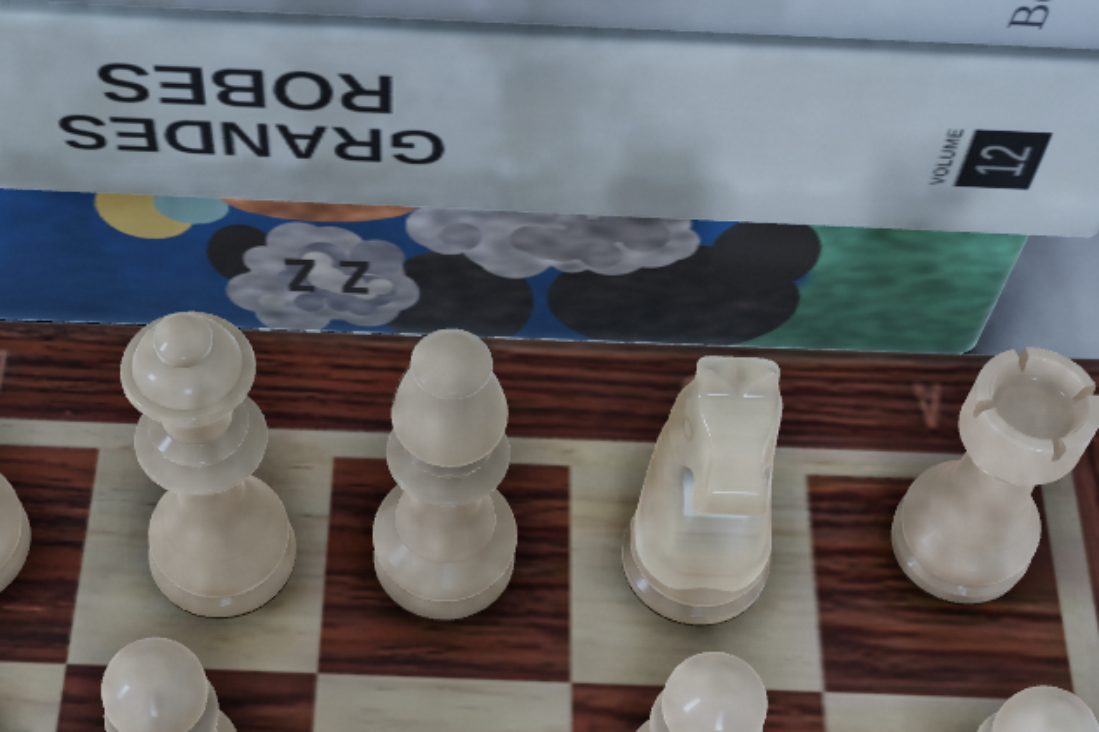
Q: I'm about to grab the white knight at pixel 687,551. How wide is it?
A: approximately 1.6 cm
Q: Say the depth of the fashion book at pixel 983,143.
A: approximately 22.8 cm
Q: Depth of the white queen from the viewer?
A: approximately 18.2 cm
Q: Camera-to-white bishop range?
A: approximately 20.4 cm
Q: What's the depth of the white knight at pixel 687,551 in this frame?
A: approximately 20.5 cm
